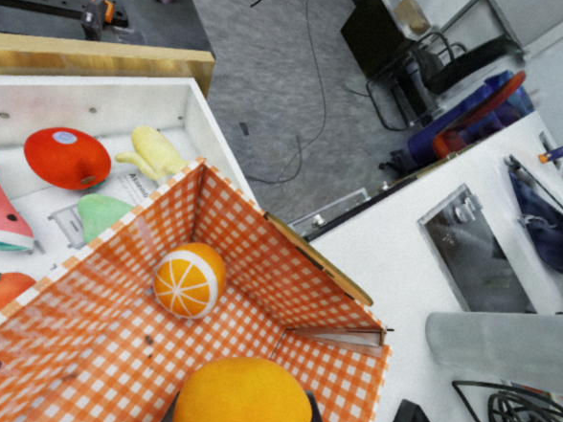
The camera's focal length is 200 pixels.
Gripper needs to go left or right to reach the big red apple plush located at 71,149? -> Left, that's it.
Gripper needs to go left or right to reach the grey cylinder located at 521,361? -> Right, that's it.
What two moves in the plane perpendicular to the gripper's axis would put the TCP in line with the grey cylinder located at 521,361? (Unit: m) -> Shift 0.296 meters to the right and 0.054 meters down.
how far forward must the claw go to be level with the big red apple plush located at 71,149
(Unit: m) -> Estimated 0.143 meters.
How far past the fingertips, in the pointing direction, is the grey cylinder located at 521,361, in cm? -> 13.4 centimeters ahead.
